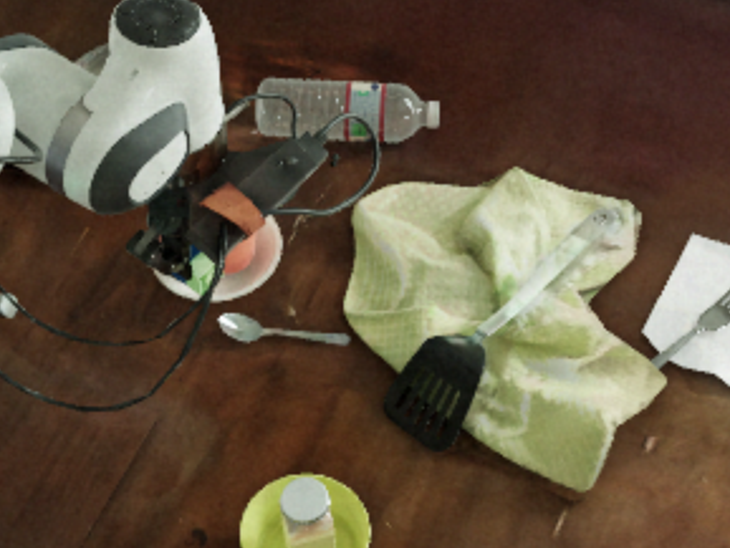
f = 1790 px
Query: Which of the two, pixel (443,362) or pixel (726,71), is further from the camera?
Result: Pixel (726,71).
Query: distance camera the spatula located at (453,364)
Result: Approx. 1.73 m.
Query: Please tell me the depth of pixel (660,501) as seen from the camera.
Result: Approx. 1.71 m.
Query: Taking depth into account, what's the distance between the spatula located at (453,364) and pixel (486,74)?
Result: Approx. 0.43 m.
